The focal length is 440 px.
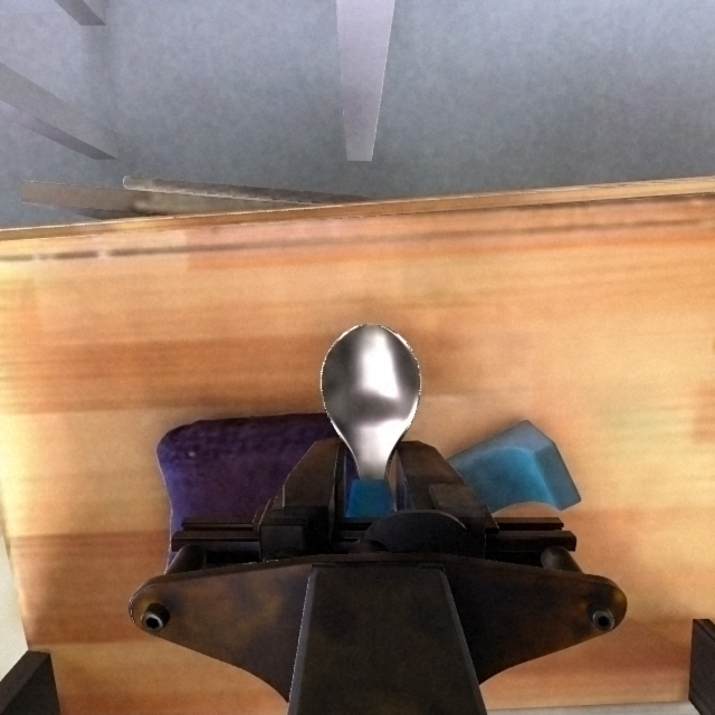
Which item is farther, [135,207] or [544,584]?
[135,207]

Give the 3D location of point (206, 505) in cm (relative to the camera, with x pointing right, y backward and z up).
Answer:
(-6.5, -18.9, -6.3)

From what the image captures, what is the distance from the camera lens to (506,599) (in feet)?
0.301

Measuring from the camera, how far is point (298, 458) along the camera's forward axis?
186mm

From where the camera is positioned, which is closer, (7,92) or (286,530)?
(286,530)

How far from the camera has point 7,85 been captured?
479 millimetres

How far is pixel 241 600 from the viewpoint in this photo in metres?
0.092

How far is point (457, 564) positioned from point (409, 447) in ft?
0.192

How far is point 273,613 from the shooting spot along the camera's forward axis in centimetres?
9.2

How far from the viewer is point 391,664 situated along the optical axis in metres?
0.067

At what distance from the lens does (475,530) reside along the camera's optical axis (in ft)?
0.347

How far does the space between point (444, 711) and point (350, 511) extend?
90 mm

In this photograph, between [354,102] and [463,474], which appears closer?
[463,474]

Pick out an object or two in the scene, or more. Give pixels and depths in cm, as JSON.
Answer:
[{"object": "spoon", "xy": [373, 365], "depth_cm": 13.9}]

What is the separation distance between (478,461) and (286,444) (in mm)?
85

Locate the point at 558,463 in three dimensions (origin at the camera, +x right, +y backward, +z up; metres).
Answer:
(0.080, -0.177, -0.042)

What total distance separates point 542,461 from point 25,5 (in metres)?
0.943

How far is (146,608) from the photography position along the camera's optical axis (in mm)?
91
